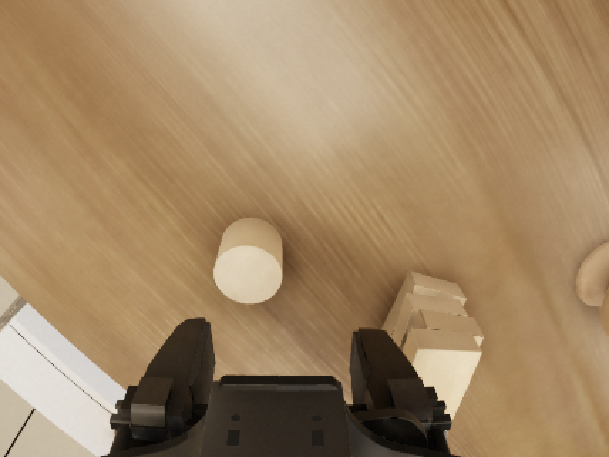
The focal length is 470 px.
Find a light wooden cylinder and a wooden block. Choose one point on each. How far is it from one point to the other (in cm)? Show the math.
Light wooden cylinder: pixel (258, 239), depth ≈ 19.5 cm
Wooden block: pixel (414, 286), depth ≈ 21.7 cm
Offset in the image plane ≈ 7.6 cm
Depth offset = 21.7 − 19.5 = 2.2 cm
Total distance = √(offset in the image plane² + depth offset²) = √(7.6² + 2.2²) = 7.9 cm
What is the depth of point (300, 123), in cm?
19.5
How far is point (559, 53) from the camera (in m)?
0.18
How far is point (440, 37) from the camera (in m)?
0.18
